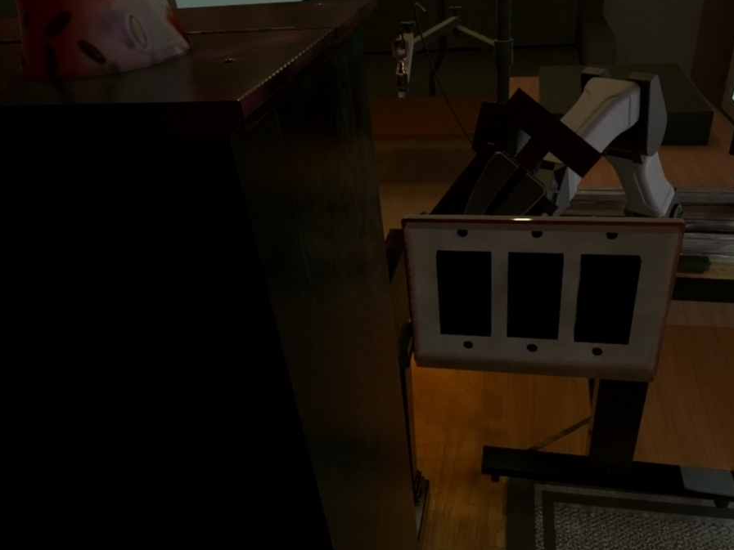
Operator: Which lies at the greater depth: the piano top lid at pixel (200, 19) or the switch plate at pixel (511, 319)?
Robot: The piano top lid.
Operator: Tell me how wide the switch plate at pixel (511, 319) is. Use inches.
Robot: 6.8 inches.
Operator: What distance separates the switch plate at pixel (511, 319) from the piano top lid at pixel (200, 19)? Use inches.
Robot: 20.4 inches.
